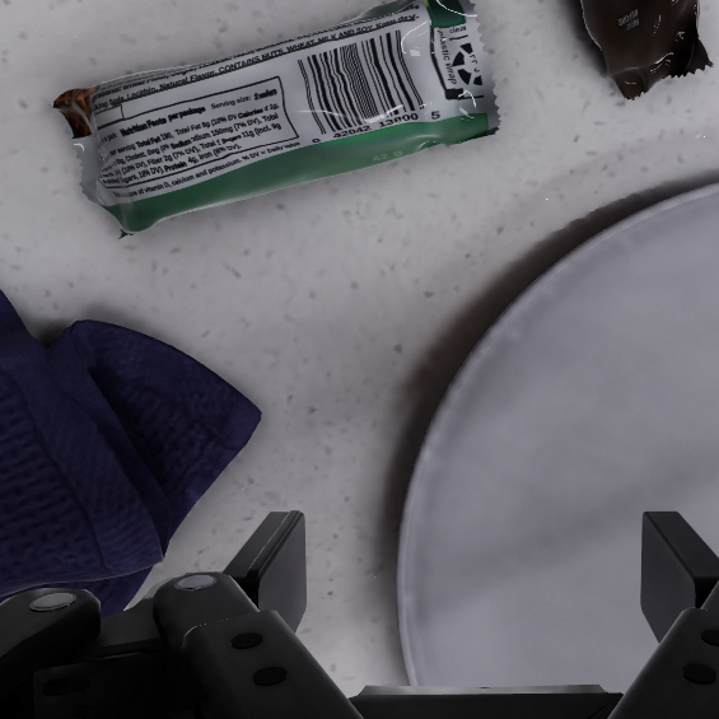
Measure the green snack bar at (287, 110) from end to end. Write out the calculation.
Physical size ~ 13.5 cm
Endpoints: (82, 170), (486, 52)
Apparent size = sqrt((486 - 82)**2 + (170 - 52)**2) = 421 px
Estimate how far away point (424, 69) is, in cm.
22.7
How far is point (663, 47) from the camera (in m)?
0.230
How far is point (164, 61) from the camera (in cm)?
24.9
